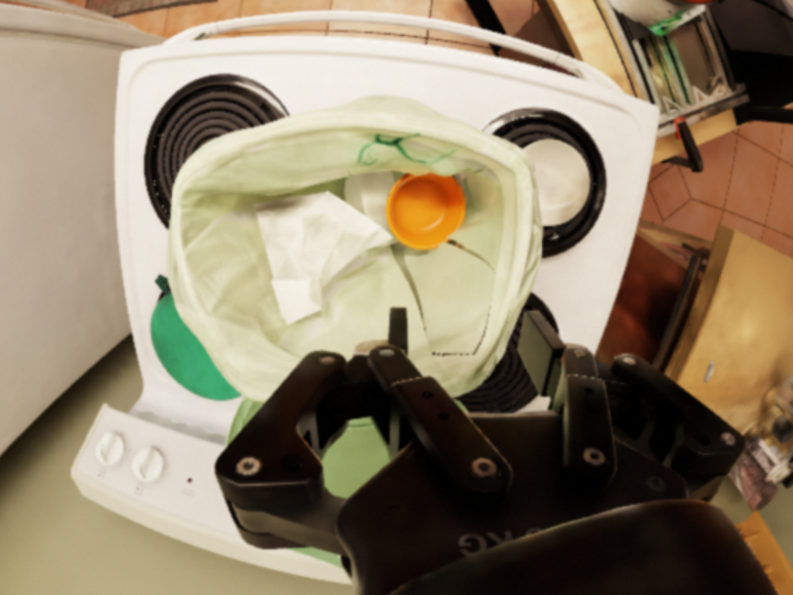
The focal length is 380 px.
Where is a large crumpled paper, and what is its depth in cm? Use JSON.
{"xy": [318, 235], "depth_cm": 33.1}
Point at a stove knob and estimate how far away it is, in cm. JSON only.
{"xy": [111, 443], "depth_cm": 41.4}
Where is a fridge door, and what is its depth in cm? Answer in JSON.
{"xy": [103, 27], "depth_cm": 48.5}
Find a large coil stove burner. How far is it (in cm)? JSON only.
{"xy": [212, 131], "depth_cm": 42.0}
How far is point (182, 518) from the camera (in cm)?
37.8
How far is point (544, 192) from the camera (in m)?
0.426
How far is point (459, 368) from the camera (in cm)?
26.8
